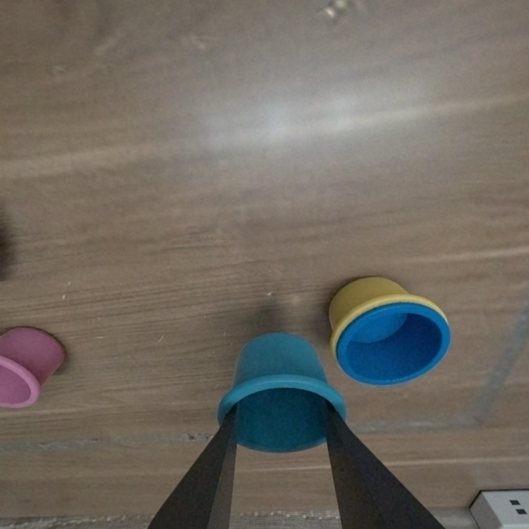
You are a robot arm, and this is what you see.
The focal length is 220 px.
Operator: How much farther forward along the gripper's axis is the blue cup near (x=392, y=342) than the fingertips?
Robot: roughly 0.062 meters
Operator: in gripper-cam coordinates, is the blue cup near (x=392, y=342) an up move or a down move?
Robot: up
Operator: am i left of the blue cup near (x=392, y=342)
Robot: yes
